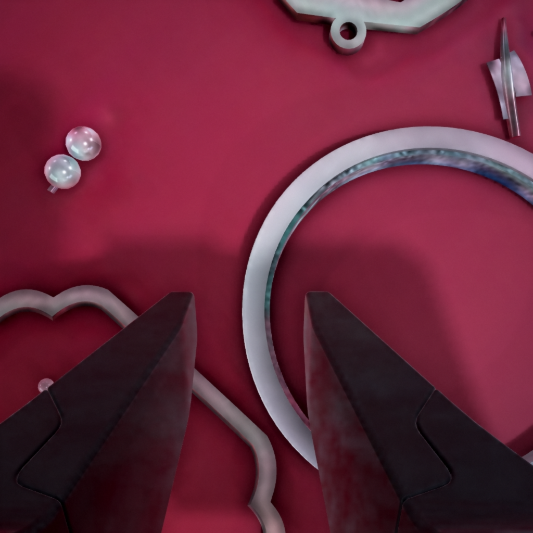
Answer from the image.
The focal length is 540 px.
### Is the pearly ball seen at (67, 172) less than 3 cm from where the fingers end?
No

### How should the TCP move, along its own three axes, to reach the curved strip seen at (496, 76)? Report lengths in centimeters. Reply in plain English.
The TCP reaches the curved strip seen at (496, 76) after a tool-frame translation of 6.2 cm right, 3.1 cm up and 6.2 cm forward.

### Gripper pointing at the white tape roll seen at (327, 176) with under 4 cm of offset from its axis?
Yes

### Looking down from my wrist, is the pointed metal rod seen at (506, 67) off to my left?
No

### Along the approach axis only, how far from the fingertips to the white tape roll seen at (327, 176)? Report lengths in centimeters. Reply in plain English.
The remaining forward travel before the fingers are even with the white tape roll seen at (327, 176) is 4.2 cm.

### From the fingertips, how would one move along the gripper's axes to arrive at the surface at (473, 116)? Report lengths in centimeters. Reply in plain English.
Along the gripper's own axes, the surface at (473, 116) is offset from the fingertips by 5.6 cm right, 2.2 cm up and 5.8 cm forward.

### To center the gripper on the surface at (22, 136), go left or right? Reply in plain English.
In this image, the surface at (22, 136) sits on the gripper's left.

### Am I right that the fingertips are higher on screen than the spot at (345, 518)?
Yes.

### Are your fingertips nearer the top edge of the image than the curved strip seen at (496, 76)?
No.

